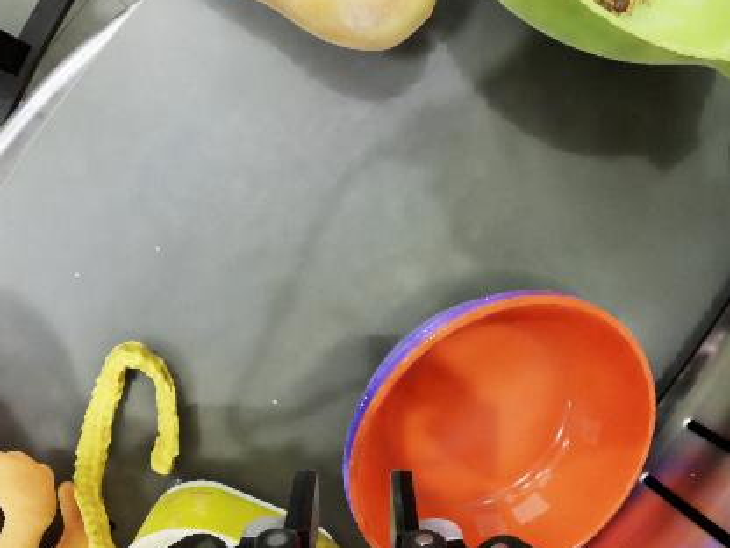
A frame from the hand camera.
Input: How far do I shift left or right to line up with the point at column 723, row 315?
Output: About 197 millimetres to the right.
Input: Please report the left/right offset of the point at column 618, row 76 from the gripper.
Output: My estimate is 135 millimetres to the right.
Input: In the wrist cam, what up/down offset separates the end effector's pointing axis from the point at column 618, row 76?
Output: Estimate: 160 millimetres up.
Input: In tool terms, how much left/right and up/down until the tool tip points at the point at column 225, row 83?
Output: Move 56 millimetres to the left and 146 millimetres up to align with the point at column 225, row 83.
